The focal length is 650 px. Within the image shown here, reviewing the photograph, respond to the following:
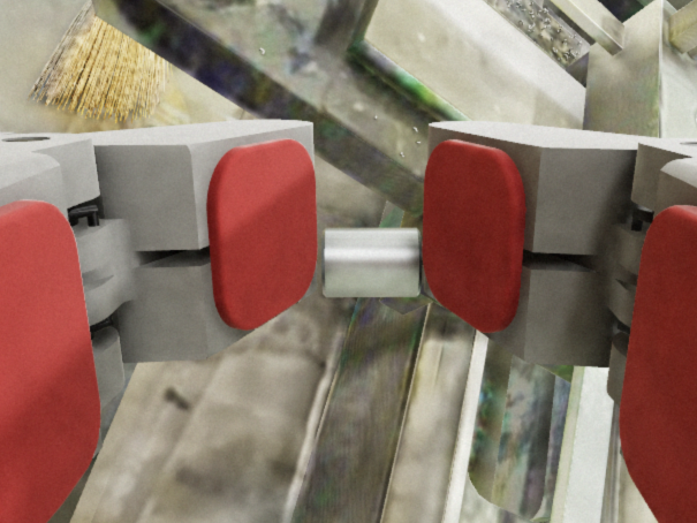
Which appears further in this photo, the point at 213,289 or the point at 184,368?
the point at 184,368

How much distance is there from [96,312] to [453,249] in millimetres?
59

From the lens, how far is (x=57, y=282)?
0.219ft

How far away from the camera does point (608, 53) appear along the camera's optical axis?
0.285m

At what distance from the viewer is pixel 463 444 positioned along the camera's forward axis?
221 millimetres

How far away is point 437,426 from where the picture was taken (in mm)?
225

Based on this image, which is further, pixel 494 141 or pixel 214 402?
pixel 214 402

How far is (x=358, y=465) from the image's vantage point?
248 mm

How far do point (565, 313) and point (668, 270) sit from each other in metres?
0.038

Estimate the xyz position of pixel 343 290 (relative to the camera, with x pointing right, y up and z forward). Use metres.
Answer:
(-0.001, -0.006, 0.137)

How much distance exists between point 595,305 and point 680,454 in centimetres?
4.1

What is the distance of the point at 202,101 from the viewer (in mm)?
1219

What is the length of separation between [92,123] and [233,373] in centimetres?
91.3

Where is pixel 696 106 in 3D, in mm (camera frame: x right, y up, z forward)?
(140, 62, 254)

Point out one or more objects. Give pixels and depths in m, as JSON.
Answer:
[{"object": "yellow straw broom", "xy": [86, 32], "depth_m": 1.111}]

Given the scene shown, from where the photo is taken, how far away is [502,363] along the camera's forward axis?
427 millimetres

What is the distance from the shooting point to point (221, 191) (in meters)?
0.099

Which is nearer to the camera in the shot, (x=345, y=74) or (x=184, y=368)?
(x=345, y=74)
